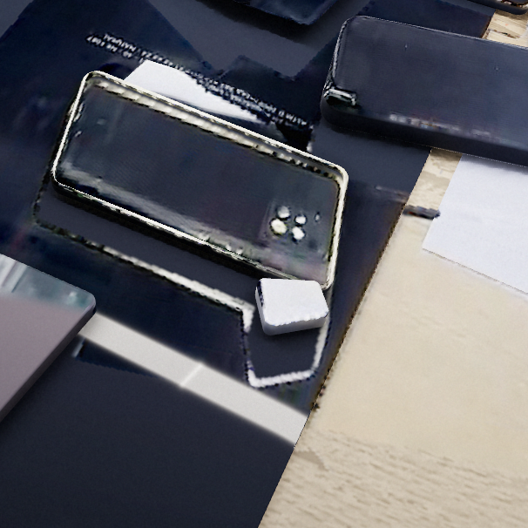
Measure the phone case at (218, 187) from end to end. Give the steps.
True size ≈ 17.0 cm
Edge pixels: (66, 127), (339, 235)
Size in pixels = sqrt((339 - 66)^2 + (235 - 127)^2) = 294 px
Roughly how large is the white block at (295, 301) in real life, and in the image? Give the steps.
True size ≈ 3.6 cm
Edge pixels: (257, 308), (324, 297)
Size in pixels = sqrt((324 - 257)^2 + (308 - 297)^2) = 68 px
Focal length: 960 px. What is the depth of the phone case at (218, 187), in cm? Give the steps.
Depth = focal length * true size / size in pixels = 960 * 17.0 / 294 = 55.5 cm
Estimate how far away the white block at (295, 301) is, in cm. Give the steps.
Depth = focal length * true size / size in pixels = 960 * 3.6 / 68 = 50.8 cm
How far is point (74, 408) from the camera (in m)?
0.481
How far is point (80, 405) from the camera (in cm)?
48.2
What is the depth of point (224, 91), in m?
0.588
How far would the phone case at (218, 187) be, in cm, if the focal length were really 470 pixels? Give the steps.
Depth = focal length * true size / size in pixels = 470 * 17.0 / 294 = 27.2 cm
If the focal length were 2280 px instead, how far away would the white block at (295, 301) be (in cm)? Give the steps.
Depth = focal length * true size / size in pixels = 2280 * 3.6 / 68 = 120.7 cm
